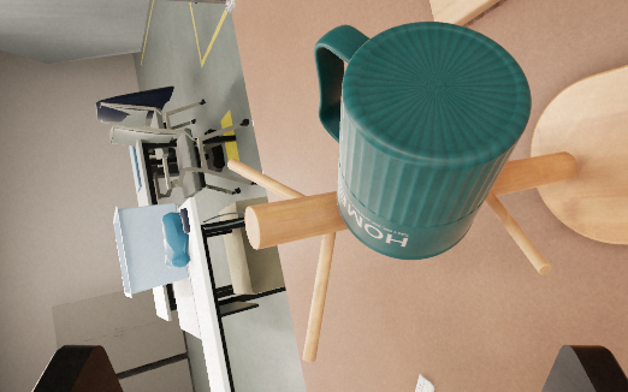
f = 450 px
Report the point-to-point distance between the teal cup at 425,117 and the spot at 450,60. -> 3.2 cm
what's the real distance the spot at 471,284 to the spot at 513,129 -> 38.1 cm
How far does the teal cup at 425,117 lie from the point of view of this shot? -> 17.3 cm
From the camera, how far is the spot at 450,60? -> 18.5 cm
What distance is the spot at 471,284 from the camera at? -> 51.1 cm
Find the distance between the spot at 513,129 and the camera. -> 16.7 cm
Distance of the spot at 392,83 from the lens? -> 18.1 cm
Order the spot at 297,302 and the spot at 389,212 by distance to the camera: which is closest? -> The spot at 389,212
